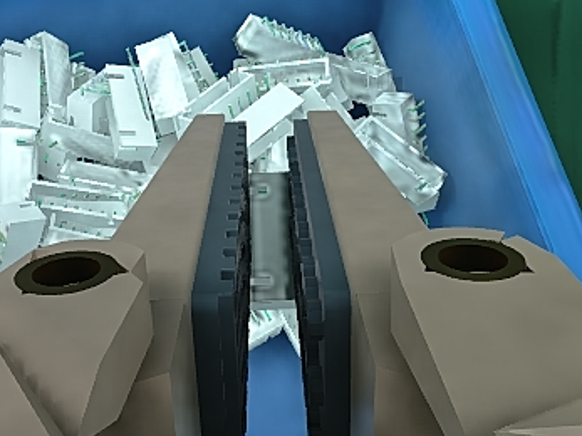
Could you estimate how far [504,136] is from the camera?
122mm

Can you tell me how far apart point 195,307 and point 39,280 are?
0.041 feet

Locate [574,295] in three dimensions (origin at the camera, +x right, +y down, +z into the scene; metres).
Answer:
(0.015, 0.004, 0.038)

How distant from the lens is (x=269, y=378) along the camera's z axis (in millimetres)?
162

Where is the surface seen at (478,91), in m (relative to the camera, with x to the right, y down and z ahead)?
(0.033, -0.022, 0.128)

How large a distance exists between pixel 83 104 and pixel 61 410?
12.2cm

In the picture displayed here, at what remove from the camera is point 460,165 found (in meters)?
0.144

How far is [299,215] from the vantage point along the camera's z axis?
0.241 ft

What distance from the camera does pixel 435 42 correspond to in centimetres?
14.4

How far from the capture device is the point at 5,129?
142 mm

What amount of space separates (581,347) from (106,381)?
0.073 ft

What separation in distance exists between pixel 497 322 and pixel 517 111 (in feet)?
0.306

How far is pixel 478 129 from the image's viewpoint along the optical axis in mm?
131

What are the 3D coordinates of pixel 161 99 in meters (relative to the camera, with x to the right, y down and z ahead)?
(-0.026, -0.024, 0.148)

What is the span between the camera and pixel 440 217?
6.42 inches

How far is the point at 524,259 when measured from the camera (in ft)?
0.140
